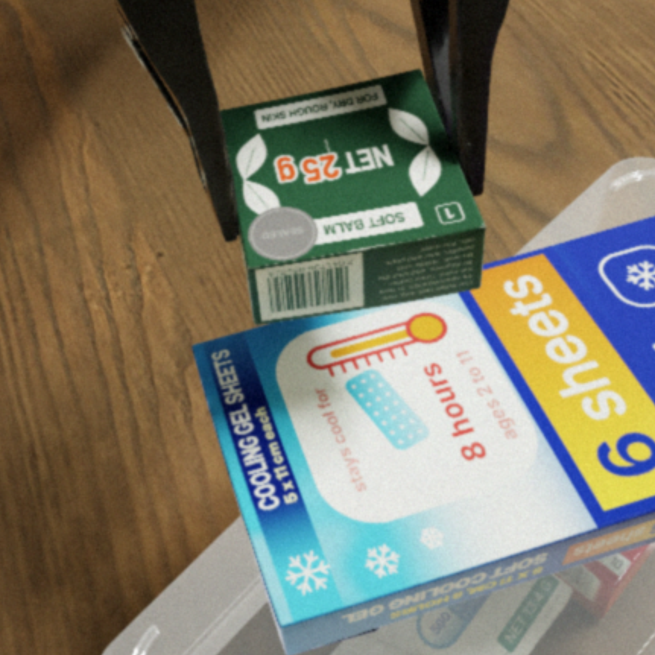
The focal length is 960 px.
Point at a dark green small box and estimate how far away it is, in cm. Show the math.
Pixel: (356, 221)
Edges: (237, 216), (464, 176)
Size in pixels = √((464 - 237)² + (216 - 176)²) = 230 px
True size ≈ 6.1 cm
Distance = focal length × true size / size in pixels = 960 × 6.1 / 230 = 25.5 cm
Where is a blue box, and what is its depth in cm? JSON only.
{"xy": [639, 446], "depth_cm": 27.1}
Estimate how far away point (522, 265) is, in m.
0.324
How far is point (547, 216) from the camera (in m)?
0.495
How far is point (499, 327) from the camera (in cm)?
30.8
